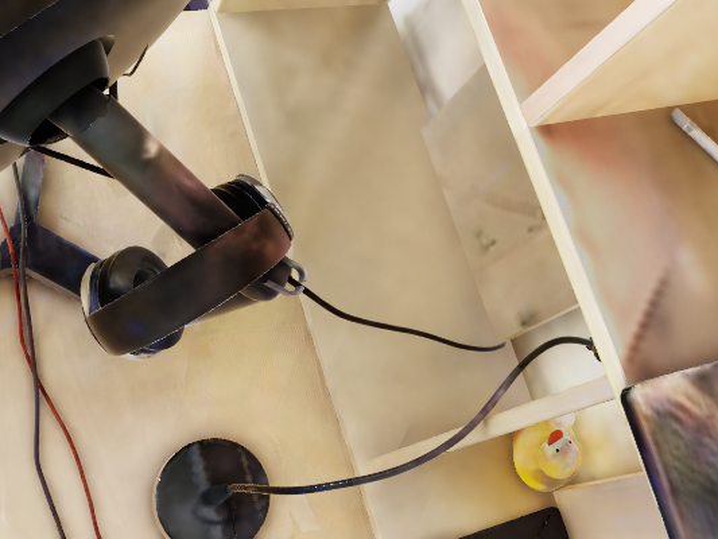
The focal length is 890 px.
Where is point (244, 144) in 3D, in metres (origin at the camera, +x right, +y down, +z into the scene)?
(-0.140, -0.153, 1.097)

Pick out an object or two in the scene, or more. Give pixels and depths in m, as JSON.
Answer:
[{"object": "black cable", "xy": [434, 337], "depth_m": 0.945}, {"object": "headphones", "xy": [115, 310], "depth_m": 0.705}]

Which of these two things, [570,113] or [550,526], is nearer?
[570,113]

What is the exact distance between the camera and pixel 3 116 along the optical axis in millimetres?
628

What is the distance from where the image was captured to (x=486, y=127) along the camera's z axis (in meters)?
1.05

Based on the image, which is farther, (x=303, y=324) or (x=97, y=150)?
(x=303, y=324)

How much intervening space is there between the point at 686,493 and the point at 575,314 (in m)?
0.51

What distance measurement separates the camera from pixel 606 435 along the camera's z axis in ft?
3.43

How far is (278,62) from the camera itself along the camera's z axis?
1133 millimetres

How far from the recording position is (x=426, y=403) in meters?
1.06

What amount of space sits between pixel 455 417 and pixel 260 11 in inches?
22.39

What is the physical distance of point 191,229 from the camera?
2.326ft

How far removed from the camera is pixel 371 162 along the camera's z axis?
1.14 m

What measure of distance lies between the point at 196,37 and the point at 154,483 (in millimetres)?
546

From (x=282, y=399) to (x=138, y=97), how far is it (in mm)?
395

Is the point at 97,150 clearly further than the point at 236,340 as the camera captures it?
No

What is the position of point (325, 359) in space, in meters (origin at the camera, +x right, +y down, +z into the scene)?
(-0.039, 0.103, 1.026)

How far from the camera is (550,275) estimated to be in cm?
100.1
